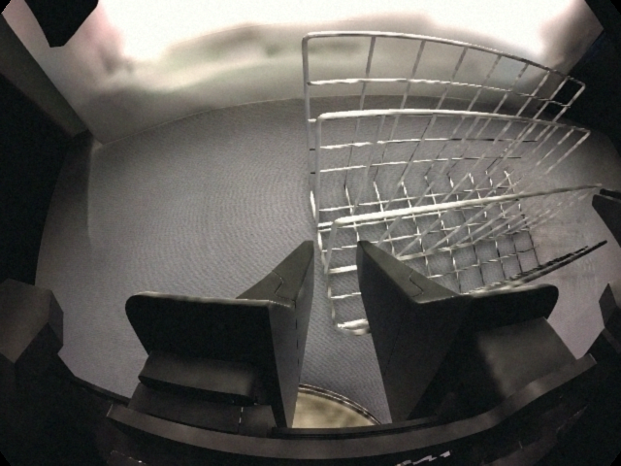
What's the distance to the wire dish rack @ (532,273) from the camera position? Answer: around 135 mm
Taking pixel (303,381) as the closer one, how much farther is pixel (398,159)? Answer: around 66 mm
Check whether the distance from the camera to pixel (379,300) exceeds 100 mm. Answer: no
